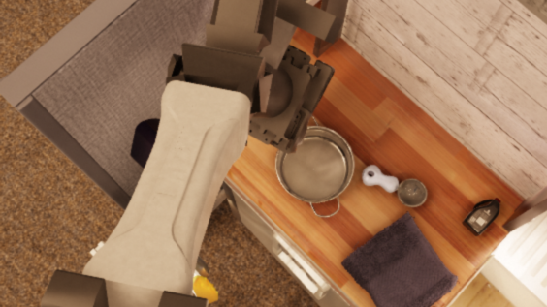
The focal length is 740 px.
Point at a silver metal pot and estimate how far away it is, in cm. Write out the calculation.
Location: (317, 161)
Opposite edges: (294, 197), (343, 136)
Size in pixels = √((343 − 294)² + (197 − 136)²) = 78 px
True size ≈ 9.5 cm
Depth = focal length × true size ÷ size in pixels = 740 × 9.5 ÷ 78 = 90.1 cm
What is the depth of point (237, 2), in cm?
63.0
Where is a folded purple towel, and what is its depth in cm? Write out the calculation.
Location: (400, 276)
Opposite edges: (369, 295), (432, 248)
Size in pixels = √((432 − 369)² + (295 − 248)²) = 79 px
True size ≈ 9.4 cm
Depth = focal length × true size ÷ size in pixels = 740 × 9.4 ÷ 79 = 88.1 cm
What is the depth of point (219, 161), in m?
0.52
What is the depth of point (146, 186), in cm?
48.0
